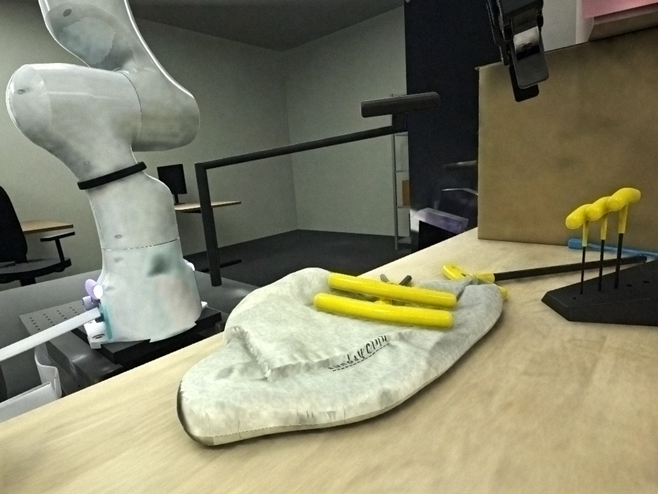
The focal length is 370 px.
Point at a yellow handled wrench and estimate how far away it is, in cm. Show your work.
Location: (414, 318)
Edge pixels: (314, 300), (452, 319)
Size in pixels = √((452 - 314)² + (319 - 300)²) = 139 px
Real size ≈ 12.9 cm
Distance from the camera = focal length × real size / size in pixels = 370 × 12.9 / 139 = 34.3 cm
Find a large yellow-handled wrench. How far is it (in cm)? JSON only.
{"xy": [449, 270], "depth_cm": 52.2}
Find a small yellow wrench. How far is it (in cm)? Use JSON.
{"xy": [615, 203], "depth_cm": 34.1}
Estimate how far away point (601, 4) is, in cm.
49.4
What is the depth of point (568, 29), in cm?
111.2
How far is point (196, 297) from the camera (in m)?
0.632
